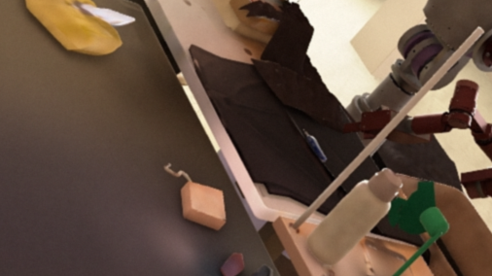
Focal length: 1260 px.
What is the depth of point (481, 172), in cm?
310.3
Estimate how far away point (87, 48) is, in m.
2.729
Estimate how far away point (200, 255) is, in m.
2.481
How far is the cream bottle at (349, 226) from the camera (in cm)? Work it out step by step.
True size ≈ 8.9 cm
Opposite edges: (332, 210), (362, 239)
Size in the image = √((362 - 332)² + (239 - 210)²) = 42 px
Depth = focal length × true size / size in the image = 1260 × 8.9 / 42 = 267.0 cm
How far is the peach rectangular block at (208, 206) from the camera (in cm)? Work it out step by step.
True size ≈ 9.3 cm
Opposite edges: (181, 198), (224, 212)
Size in the image = √((224 - 181)² + (212 - 198)²) = 45 px
Depth = focal length × true size / size in the image = 1260 × 9.3 / 45 = 260.4 cm
